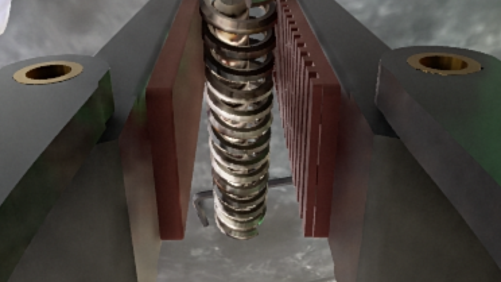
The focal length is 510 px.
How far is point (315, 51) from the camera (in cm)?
6.7
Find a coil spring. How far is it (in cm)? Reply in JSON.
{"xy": [229, 118], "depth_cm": 12.0}
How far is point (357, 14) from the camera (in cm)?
15.9
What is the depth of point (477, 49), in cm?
16.9
